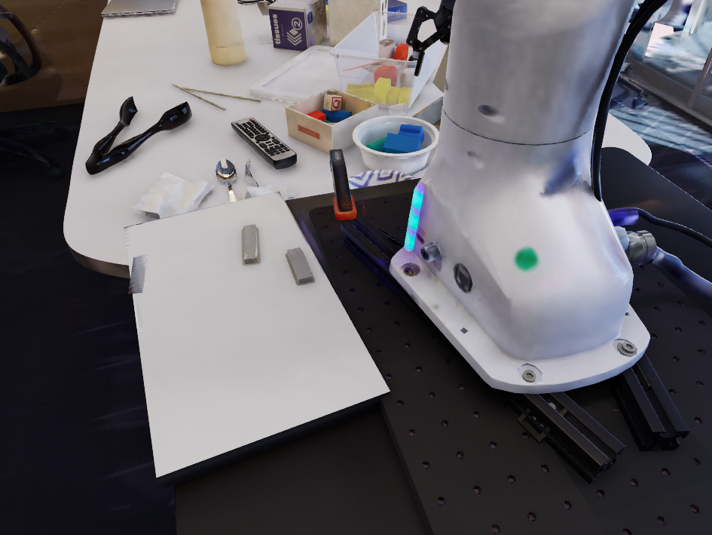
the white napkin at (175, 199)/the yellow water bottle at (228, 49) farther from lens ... the yellow water bottle
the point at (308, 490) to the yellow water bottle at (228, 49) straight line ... 124 centimeters
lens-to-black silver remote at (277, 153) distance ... 95 centimeters
